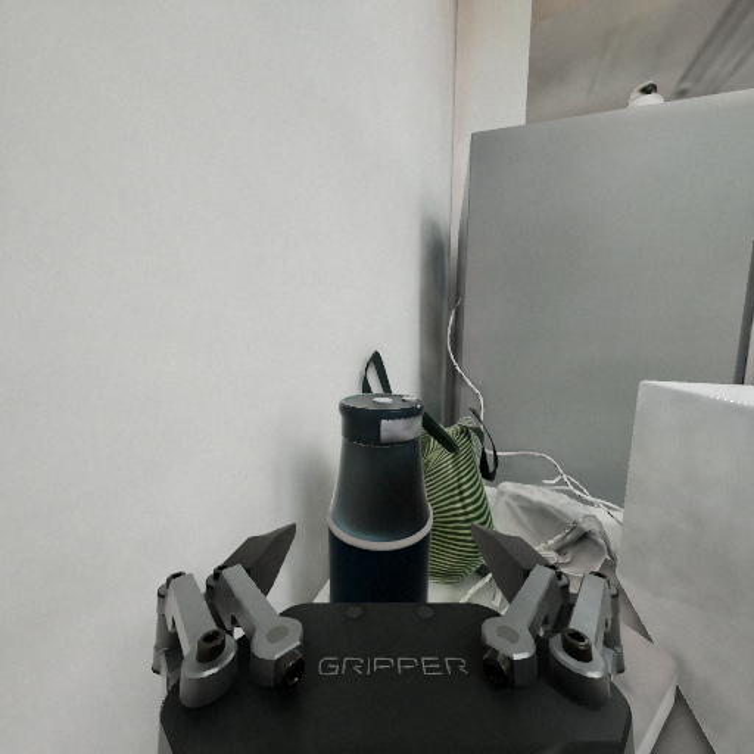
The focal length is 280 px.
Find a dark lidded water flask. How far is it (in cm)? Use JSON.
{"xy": [380, 497], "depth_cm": 21.1}
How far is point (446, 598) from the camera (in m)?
0.331
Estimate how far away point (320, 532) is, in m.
0.342
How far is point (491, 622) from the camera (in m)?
0.066
